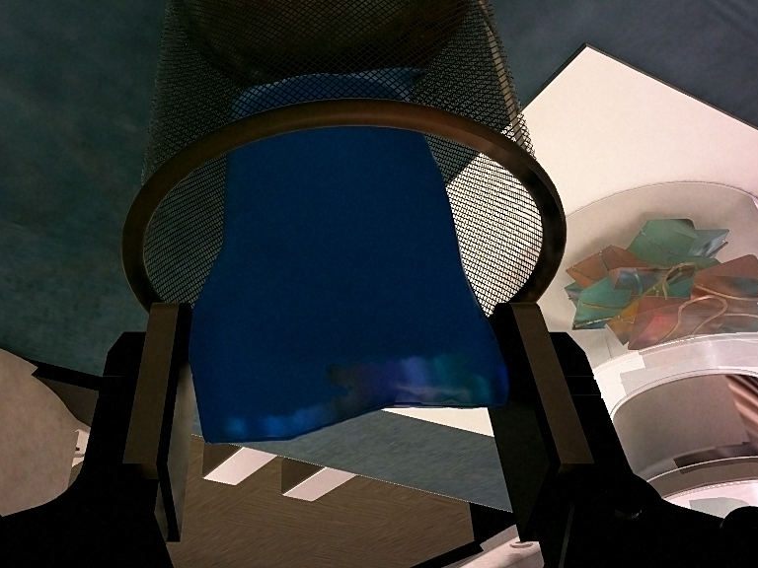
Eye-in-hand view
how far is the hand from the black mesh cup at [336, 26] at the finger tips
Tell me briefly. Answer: The black mesh cup at [336, 26] is located 116 millimetres from the end effector's fingertips.
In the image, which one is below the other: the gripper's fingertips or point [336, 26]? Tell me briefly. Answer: The gripper's fingertips appear below point [336, 26] in the image.
